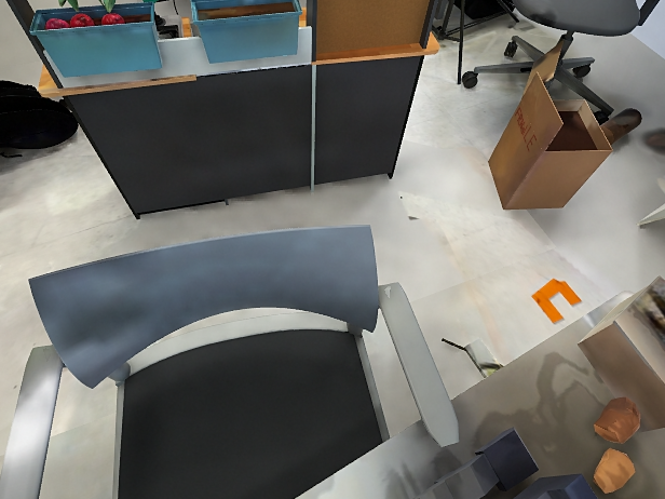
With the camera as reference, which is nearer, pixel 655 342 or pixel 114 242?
pixel 655 342

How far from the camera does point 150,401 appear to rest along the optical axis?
30.41 inches

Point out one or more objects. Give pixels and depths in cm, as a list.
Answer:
- chair (233, 404): 77.4 cm
- blue planter box (249, 32): 100.4 cm

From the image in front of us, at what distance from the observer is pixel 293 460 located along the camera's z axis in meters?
0.723

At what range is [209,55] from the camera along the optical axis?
3.383ft

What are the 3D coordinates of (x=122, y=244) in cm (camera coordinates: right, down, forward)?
(-76.2, -1.7, 147.0)

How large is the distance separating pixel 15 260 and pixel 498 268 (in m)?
1.721

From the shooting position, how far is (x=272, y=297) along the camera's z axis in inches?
28.47

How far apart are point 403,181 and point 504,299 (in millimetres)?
613

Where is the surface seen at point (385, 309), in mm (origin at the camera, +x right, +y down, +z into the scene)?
(91, 102, 695)

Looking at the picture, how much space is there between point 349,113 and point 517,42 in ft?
4.388

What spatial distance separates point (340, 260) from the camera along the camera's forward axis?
0.642 meters

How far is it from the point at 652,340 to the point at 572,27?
4.651ft

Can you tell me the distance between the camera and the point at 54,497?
41.79 inches

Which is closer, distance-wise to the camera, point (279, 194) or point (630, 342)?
point (630, 342)

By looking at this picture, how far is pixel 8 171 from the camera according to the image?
161.8cm

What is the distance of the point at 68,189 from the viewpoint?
62.47 inches

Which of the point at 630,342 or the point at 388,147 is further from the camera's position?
the point at 388,147
